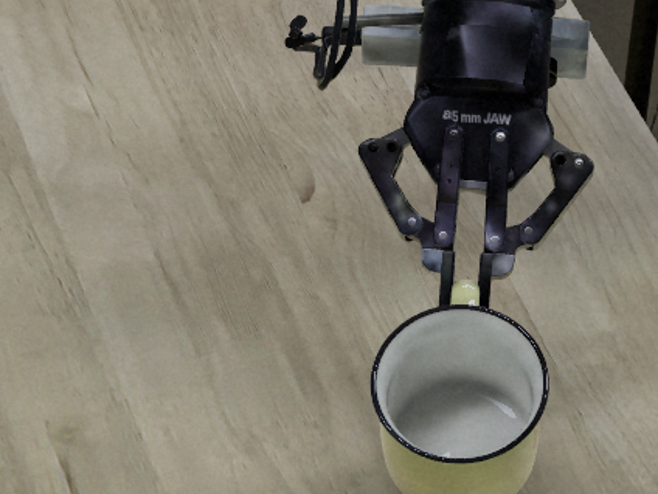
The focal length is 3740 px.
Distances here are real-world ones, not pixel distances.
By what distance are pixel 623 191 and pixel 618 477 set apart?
0.876 ft

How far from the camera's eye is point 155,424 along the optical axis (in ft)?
6.993

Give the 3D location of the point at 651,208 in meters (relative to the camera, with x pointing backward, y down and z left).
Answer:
(-2.320, -0.024, -0.200)

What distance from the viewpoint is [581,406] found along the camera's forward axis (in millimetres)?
2169

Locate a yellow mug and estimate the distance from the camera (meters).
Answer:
[469, 448], 2.087 meters

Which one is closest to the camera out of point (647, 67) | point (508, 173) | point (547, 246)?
point (508, 173)

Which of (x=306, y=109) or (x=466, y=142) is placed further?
(x=306, y=109)

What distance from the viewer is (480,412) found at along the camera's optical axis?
209.8 cm

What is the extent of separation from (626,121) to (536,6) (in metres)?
0.315

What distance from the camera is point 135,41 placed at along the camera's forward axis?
2422mm

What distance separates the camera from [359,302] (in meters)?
2.230

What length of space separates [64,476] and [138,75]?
1.260 ft

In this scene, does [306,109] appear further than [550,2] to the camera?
Yes

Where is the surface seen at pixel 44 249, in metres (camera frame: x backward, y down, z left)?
(-2.249, 0.001, 0.171)

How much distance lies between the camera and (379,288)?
88.23 inches

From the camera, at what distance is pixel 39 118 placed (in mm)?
2350

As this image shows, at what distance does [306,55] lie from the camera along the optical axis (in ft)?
7.949

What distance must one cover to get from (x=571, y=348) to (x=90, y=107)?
0.363 meters
